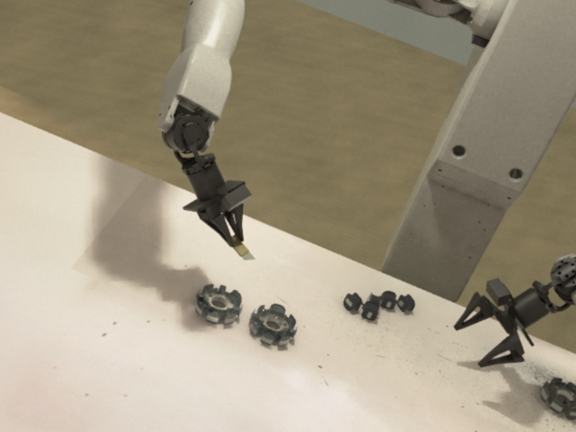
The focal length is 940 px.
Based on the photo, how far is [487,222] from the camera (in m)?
2.013

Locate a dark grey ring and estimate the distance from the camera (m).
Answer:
(549, 391), 1.787 m

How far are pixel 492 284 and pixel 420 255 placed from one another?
0.438 m

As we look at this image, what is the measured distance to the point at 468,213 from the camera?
2014 millimetres

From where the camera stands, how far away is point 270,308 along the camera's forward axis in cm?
171.0

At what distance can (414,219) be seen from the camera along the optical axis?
80.71 inches

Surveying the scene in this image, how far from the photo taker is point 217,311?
165.8 centimetres

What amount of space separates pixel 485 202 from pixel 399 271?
259 millimetres

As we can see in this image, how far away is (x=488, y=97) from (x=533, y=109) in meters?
0.086

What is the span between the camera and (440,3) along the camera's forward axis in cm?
183.7

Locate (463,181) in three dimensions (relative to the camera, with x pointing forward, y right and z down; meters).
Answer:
(1.947, 0.358, -0.070)

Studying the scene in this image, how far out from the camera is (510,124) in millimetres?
1832

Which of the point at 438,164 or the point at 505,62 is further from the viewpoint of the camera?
the point at 438,164

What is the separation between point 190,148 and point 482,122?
60.4 centimetres

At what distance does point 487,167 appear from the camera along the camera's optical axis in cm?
188.7

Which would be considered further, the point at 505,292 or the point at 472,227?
the point at 472,227

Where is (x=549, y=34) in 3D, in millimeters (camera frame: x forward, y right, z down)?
(1734, 473, -328)

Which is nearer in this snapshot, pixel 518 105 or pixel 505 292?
pixel 505 292
